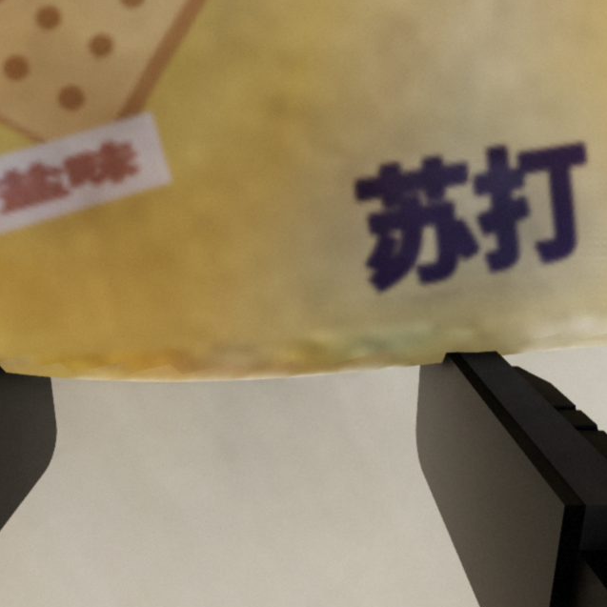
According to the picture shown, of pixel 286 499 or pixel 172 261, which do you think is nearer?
pixel 172 261

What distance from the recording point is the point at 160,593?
0.531 ft

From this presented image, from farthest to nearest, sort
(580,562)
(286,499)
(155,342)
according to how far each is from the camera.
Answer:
(286,499) > (155,342) > (580,562)

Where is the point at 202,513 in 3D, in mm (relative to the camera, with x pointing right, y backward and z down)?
(-32, -159, 65)

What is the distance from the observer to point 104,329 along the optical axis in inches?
2.32

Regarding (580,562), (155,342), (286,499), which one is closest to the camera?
(580,562)

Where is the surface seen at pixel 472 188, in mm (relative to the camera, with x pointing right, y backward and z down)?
(20, -57, -14)

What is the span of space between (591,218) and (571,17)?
2.4 cm

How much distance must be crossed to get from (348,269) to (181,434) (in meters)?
0.115

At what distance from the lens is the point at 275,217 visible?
0.186 feet

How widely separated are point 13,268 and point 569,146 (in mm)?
68

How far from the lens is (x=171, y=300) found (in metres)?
0.058

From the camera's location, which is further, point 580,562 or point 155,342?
point 155,342

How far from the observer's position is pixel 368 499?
0.162 m

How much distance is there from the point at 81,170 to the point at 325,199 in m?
0.029

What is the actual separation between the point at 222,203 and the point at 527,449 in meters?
0.040

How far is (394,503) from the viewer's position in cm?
16.3

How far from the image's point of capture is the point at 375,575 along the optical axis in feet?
0.543

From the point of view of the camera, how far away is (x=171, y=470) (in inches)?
6.16

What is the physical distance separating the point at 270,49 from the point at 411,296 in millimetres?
34

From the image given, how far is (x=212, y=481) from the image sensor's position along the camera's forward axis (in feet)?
0.518

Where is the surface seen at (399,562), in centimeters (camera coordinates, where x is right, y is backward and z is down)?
(3.0, -16.6, 8.2)
